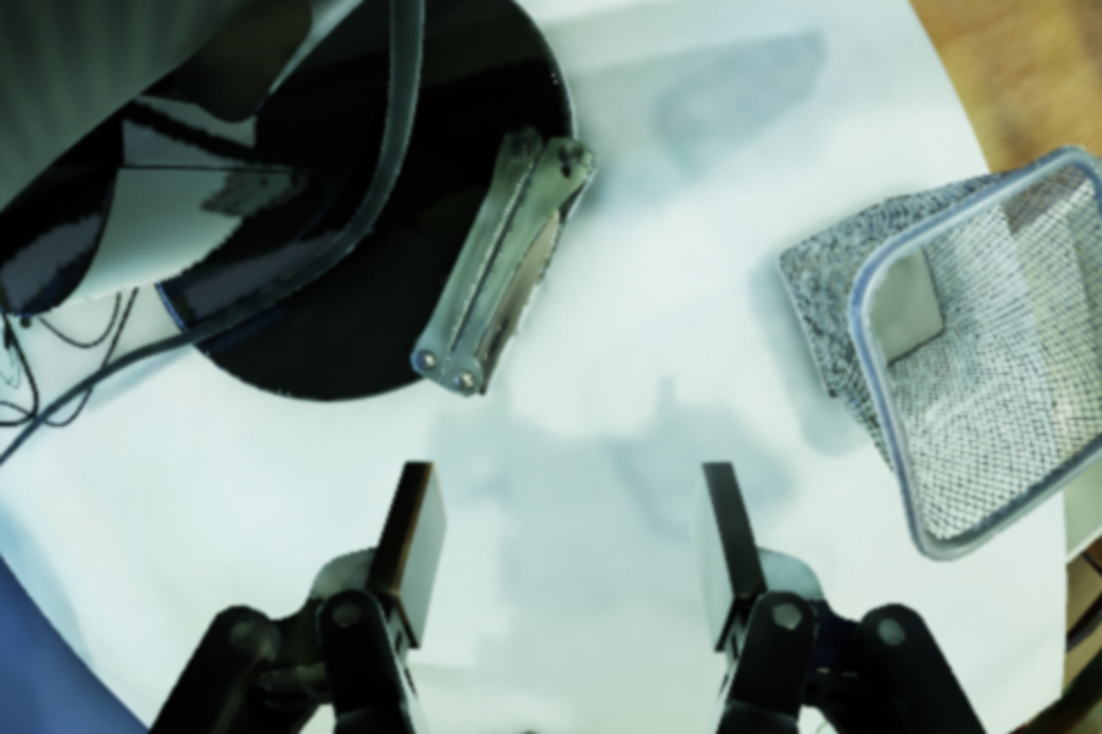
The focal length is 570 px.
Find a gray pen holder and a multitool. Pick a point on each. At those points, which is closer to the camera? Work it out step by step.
Gray pen holder: pixel (869, 261), depth ≈ 11.3 cm
Multitool: pixel (517, 221), depth ≈ 18.5 cm
Depths: 11.3 < 18.5
Closer to the camera: gray pen holder
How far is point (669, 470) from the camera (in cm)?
24.8
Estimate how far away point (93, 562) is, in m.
0.290
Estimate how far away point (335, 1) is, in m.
0.045
